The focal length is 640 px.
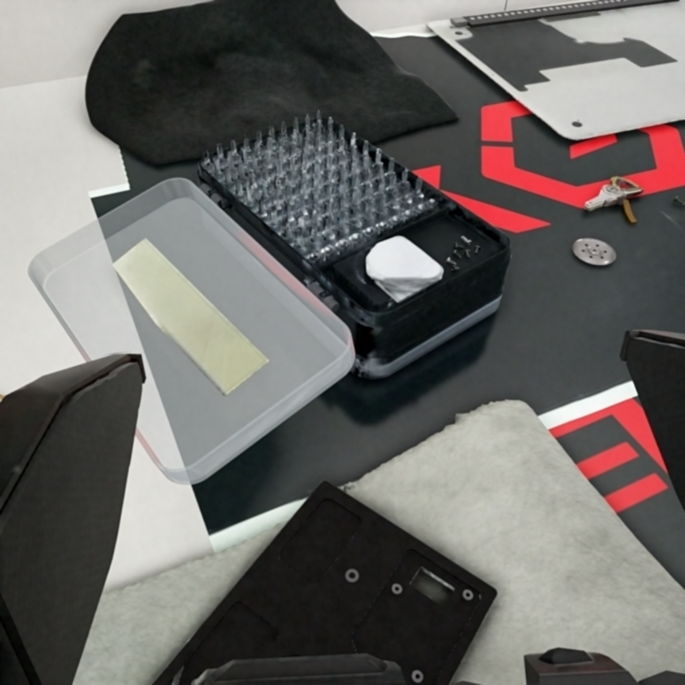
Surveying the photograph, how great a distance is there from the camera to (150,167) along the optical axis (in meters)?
0.398

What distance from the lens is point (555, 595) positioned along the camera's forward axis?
0.678ft

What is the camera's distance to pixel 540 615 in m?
0.203

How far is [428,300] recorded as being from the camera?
272mm

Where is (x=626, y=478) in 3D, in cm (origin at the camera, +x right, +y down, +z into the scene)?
(11.4, 5.4, 25.4)

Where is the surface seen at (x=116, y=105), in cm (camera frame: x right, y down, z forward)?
(-15.3, -16.0, 43.0)

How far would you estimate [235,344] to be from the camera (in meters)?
0.279

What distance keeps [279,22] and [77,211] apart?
0.226 meters

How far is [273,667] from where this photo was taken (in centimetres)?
3.0

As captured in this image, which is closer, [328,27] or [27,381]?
[27,381]

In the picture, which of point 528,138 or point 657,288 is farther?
point 528,138

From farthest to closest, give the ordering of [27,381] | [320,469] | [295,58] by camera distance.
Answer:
[295,58], [27,381], [320,469]

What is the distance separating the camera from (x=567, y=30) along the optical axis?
574mm

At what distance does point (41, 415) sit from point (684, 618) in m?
0.208

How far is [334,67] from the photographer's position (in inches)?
18.80

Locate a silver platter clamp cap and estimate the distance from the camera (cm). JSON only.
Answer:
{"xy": [595, 260], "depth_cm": 34.6}

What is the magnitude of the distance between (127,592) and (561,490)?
0.154 meters

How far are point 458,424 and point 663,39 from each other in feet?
1.653
